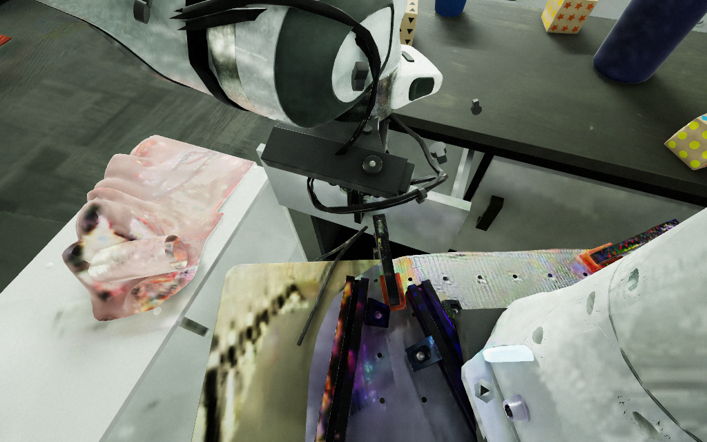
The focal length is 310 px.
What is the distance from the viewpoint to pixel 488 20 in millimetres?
610

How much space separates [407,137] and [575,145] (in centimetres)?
34.3

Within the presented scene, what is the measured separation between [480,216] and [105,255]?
627mm

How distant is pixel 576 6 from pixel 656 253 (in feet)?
1.987

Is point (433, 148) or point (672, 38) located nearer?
point (433, 148)

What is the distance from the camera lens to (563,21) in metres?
0.562

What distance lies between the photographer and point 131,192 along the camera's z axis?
55.6cm

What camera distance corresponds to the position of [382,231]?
0.357 metres

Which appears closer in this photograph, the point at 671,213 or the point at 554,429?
the point at 554,429

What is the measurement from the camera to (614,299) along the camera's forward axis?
158 mm

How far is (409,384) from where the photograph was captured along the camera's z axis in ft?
1.000

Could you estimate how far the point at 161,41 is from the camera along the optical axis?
0.621 feet

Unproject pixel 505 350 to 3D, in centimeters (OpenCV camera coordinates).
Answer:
(11.1, 9.5, 22.8)

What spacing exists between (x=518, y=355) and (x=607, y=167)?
361 mm

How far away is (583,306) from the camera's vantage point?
0.182m

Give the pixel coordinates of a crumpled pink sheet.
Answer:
[125,231]

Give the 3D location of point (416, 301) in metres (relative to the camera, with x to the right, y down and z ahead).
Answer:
(0.065, 0.083, 0.321)

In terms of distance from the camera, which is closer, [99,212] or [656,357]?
[656,357]
